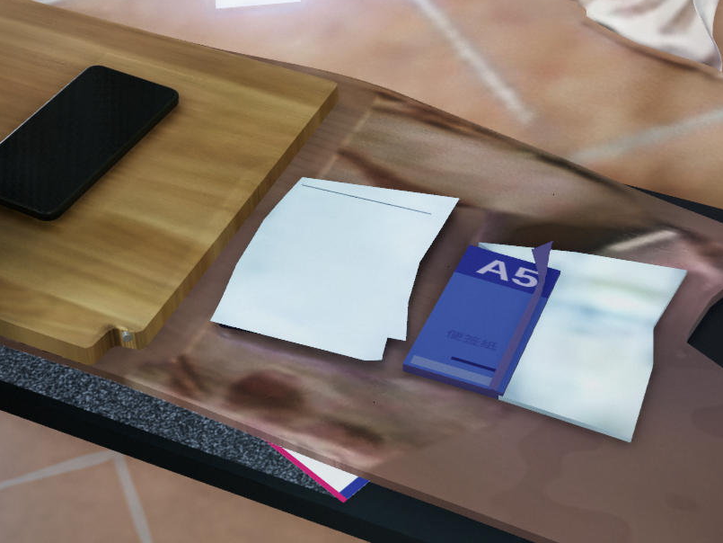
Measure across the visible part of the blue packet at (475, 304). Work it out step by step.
True span ~ 7.0 cm
Edges: (443, 289), (533, 332)
Span in the image = sqrt((533 - 443)**2 + (332 - 289)**2) = 100 px
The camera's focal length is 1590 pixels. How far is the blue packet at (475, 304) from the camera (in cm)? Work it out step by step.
Distance = focal length * true span / span in the image = 1590 * 7.0 / 100 = 111.3 cm
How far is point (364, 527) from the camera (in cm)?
95.0
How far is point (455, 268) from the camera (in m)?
1.10
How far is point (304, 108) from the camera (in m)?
1.21
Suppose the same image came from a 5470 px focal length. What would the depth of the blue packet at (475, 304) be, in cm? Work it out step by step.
Distance = focal length * true span / span in the image = 5470 * 7.0 / 100 = 382.9 cm
